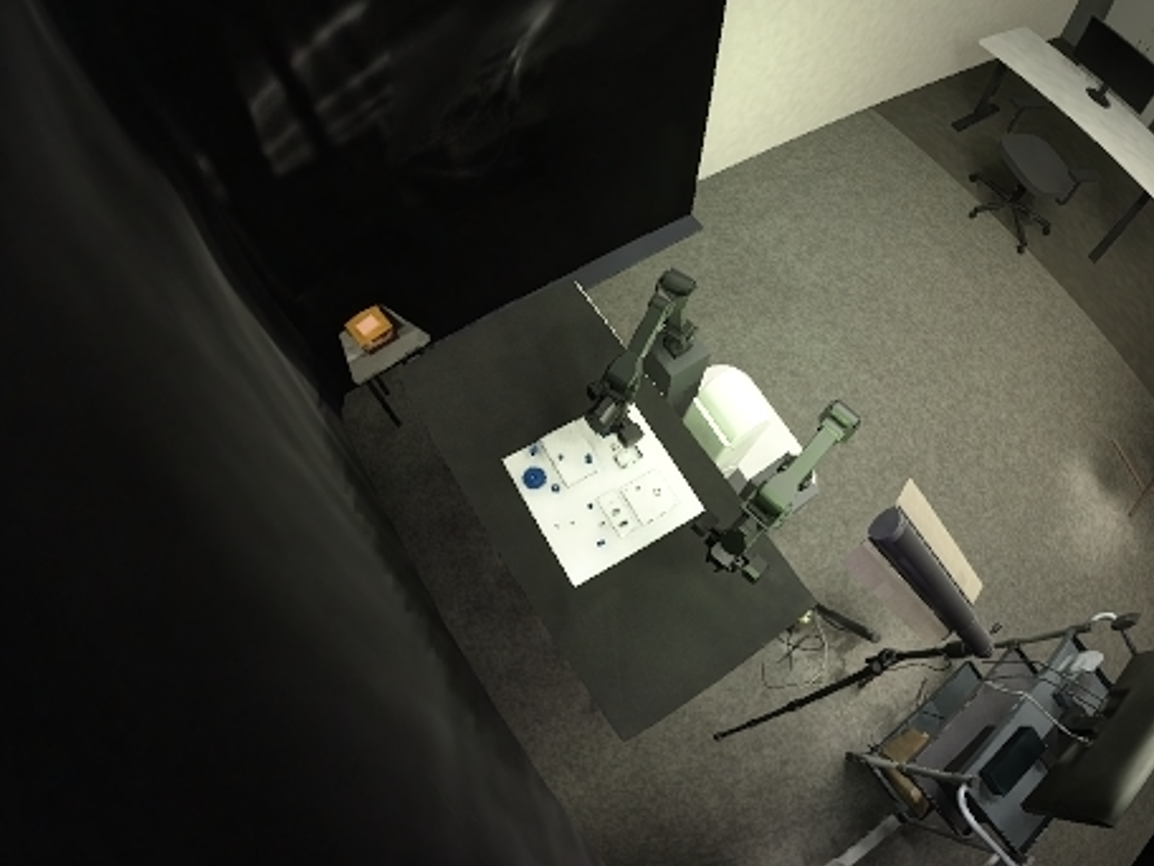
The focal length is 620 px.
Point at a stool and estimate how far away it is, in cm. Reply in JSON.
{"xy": [408, 335], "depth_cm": 221.6}
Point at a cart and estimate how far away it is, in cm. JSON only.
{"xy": [978, 700], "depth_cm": 163.0}
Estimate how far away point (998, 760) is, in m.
1.233
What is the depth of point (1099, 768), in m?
0.983
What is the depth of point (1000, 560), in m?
2.314
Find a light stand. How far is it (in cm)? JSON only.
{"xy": [950, 598], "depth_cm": 77.2}
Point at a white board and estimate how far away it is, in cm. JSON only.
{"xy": [623, 477], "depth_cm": 159.7}
